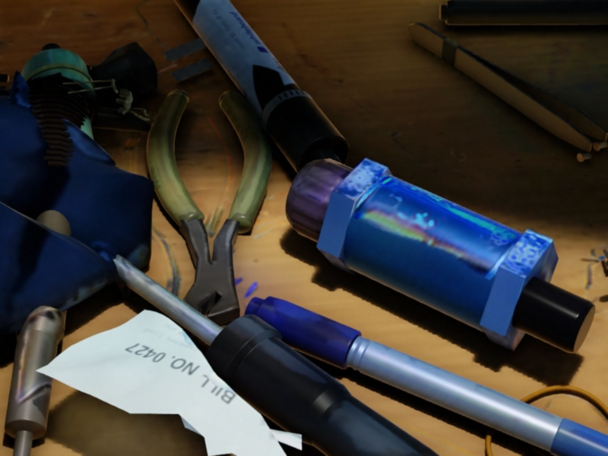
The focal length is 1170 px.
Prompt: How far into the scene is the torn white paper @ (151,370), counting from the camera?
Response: about 329 mm

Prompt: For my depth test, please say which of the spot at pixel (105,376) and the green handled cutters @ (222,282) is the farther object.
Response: the green handled cutters @ (222,282)

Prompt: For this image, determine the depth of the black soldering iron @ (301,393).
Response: about 330 mm

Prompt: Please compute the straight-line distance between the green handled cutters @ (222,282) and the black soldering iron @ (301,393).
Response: about 63 mm

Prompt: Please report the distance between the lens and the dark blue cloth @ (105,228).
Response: about 382 mm

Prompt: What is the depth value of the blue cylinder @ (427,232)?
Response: about 360 mm

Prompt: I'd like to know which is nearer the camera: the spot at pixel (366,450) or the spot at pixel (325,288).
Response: the spot at pixel (366,450)

